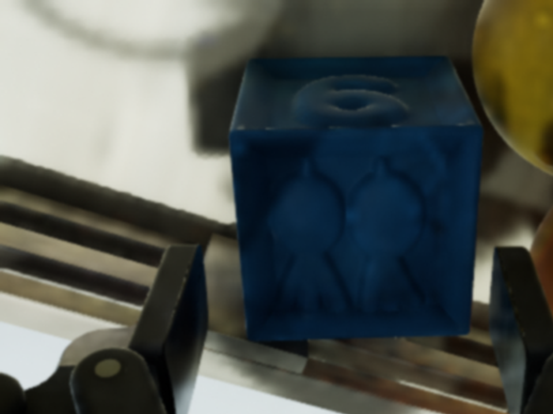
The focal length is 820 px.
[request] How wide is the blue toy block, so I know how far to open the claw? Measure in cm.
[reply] 5.4 centimetres
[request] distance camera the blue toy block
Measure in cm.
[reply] 18.0 centimetres
